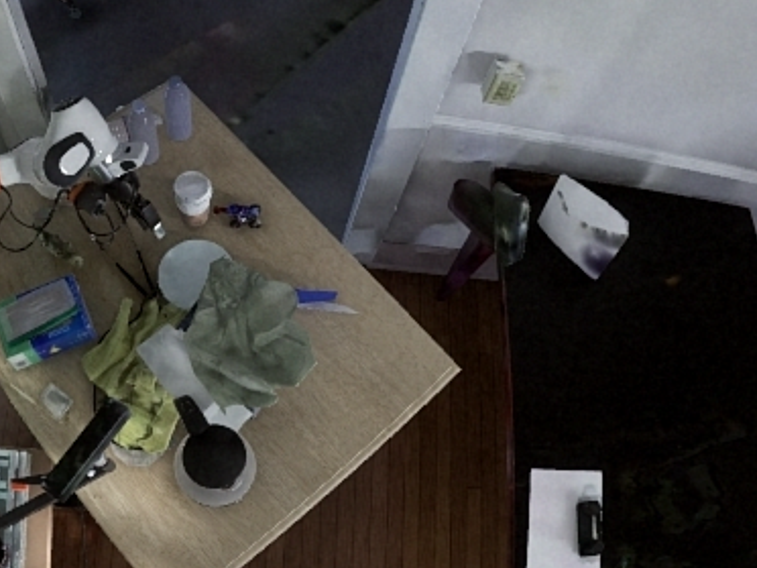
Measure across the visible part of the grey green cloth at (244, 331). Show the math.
Real size ~ 19.3 cm
Endpoints: (187, 348), (292, 317)
Size in the image = sqrt((292 - 187)**2 + (348 - 317)**2) = 109 px
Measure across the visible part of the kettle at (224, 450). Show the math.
Real size ~ 13.2 cm
Endpoints: (177, 450), (251, 450)
Size in the image = 251 - 177 = 74 px
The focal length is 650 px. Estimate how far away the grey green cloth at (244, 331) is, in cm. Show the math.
Depth = focal length * real size / size in the image = 650 * 19.3 / 109 = 115.1 cm
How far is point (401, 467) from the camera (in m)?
2.136
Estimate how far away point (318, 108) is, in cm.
276.6
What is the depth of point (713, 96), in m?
1.440
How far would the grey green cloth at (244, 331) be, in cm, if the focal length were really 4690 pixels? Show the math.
Depth = focal length * real size / size in the image = 4690 * 19.3 / 109 = 830.4 cm
